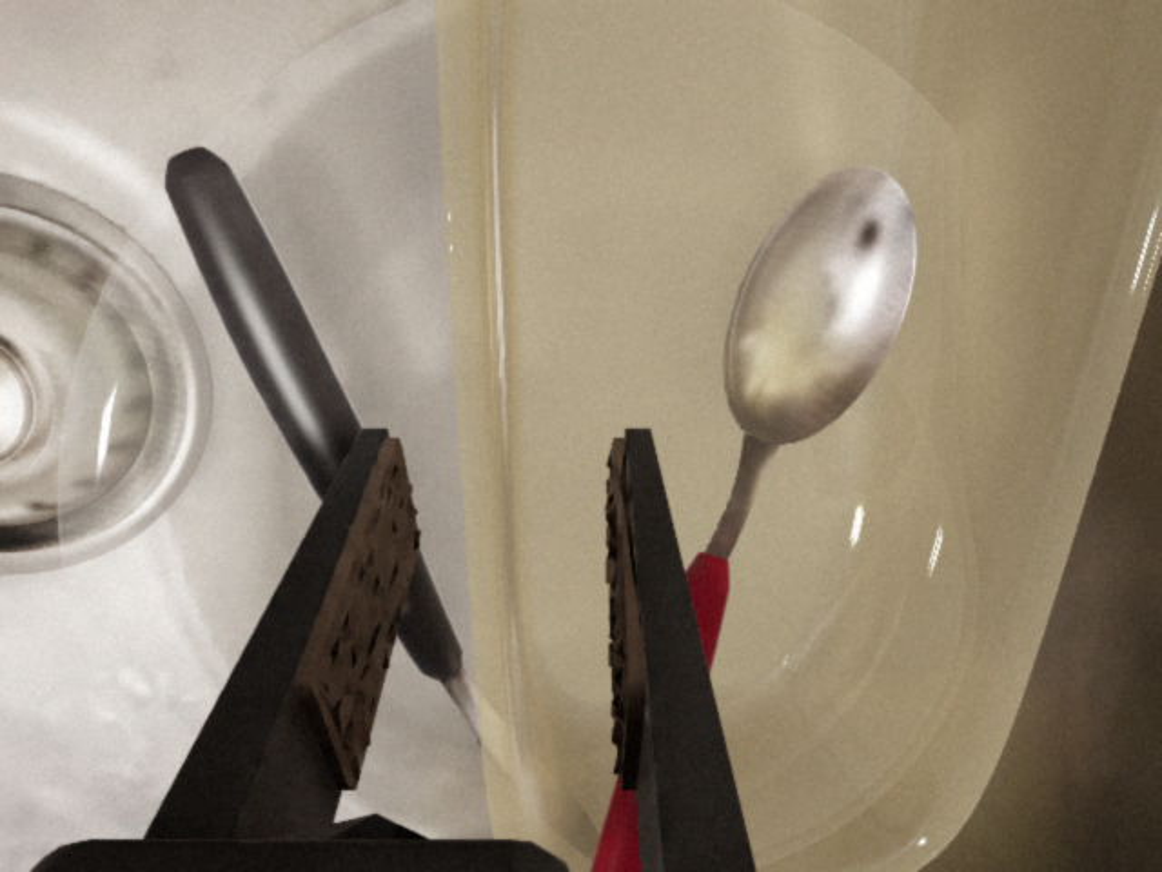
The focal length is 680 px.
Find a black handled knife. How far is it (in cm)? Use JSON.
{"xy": [304, 407], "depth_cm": 12.5}
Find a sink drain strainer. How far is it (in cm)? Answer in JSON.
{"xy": [44, 202], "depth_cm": 13.7}
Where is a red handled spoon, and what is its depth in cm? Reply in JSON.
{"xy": [814, 298], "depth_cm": 14.8}
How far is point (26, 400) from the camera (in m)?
0.130
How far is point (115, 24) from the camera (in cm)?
13.3
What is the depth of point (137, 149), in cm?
14.0
